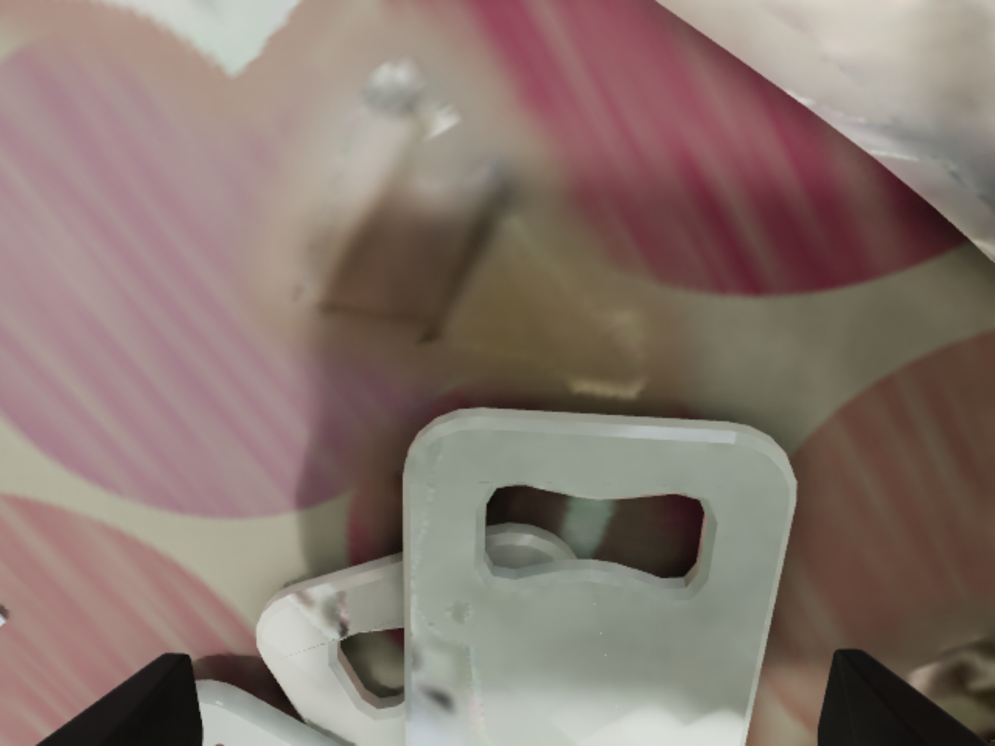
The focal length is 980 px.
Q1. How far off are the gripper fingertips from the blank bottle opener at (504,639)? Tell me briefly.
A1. 0.019 metres, roughly.

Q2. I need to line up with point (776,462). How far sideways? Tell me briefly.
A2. Looks like 0.032 metres right.

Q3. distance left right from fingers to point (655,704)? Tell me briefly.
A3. Just about 0.020 metres right.

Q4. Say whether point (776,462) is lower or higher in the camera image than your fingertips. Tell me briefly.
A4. In the camera image, point (776,462) appears higher than the fingertips.

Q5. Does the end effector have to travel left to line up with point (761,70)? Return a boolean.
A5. false

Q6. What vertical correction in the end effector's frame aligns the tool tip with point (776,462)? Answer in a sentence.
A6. Shift 0.021 metres up.

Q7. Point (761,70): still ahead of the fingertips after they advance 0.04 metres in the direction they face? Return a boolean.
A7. false

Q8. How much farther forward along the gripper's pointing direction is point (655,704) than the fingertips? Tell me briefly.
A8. Approx. 0.017 metres.

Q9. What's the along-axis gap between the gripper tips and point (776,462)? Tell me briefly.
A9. Looks like 0.017 metres.

